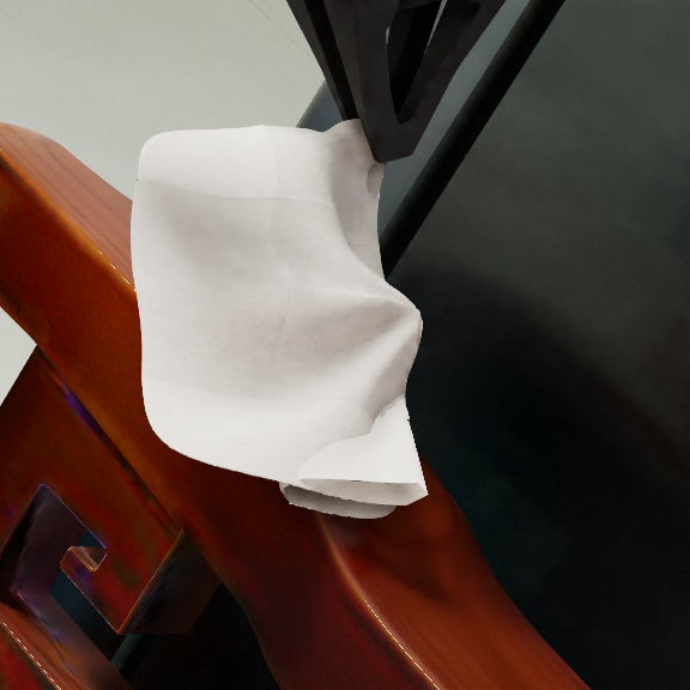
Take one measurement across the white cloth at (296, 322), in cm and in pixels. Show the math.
Real size: about 9.0 cm
Edge pixels: (141, 333), (420, 314)
Size in the image = sqrt((420 - 141)^2 + (333 - 314)^2) = 280 px
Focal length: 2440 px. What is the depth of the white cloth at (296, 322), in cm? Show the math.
Depth = focal length * real size / size in the image = 2440 * 9.0 / 280 = 78.4 cm
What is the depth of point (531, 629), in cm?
76.5
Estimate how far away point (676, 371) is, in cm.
86.4
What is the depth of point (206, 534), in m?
0.753
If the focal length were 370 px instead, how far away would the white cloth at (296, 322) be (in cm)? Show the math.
Depth = focal length * real size / size in the image = 370 * 9.0 / 280 = 11.9 cm
